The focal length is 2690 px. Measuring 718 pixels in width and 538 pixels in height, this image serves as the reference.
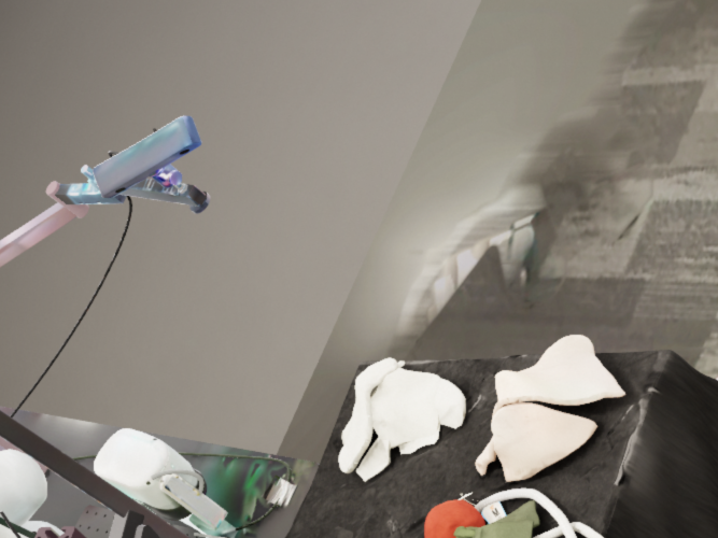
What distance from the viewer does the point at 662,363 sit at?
3.610 metres

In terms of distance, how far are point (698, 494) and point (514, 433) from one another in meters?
0.262

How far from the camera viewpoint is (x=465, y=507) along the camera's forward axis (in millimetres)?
3641

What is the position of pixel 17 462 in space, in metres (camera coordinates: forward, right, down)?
(3.826, -0.485, 0.275)

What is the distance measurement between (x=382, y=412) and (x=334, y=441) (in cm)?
15.6

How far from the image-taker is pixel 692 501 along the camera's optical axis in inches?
142.66

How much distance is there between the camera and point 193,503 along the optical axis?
397.4 cm

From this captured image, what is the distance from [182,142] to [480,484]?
62.7cm

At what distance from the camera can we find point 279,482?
4076 millimetres

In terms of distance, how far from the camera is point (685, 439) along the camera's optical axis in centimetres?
362.3

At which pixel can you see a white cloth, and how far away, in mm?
(407, 397), 3871 mm

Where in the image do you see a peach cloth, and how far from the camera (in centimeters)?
[534,428], 361.7 centimeters

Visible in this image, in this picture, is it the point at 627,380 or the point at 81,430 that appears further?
the point at 81,430

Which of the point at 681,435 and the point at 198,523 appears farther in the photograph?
the point at 198,523

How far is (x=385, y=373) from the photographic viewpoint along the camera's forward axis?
3.885 metres

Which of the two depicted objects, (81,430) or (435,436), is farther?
(81,430)

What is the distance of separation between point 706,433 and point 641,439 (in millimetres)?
127

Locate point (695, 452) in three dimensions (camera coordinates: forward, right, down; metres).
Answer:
(3.630, 0.455, 0.248)

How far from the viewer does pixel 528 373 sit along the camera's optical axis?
143.76 inches
